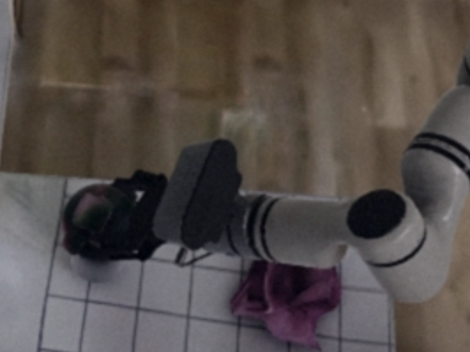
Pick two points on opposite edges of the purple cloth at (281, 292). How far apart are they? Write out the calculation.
True span ~ 12.2 cm
Opposite edges: (243, 278), (329, 311)
Span in pixels = sqrt((329 - 243)**2 + (311 - 278)**2) = 92 px
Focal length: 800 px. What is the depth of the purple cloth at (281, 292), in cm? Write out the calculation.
Depth = focal length * true span / span in pixels = 800 * 12.2 / 92 = 106.1 cm
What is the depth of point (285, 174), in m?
1.966
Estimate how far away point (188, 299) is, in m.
1.064
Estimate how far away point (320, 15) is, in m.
2.174
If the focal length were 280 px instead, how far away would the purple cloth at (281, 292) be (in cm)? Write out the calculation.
Depth = focal length * true span / span in pixels = 280 * 12.2 / 92 = 37.1 cm
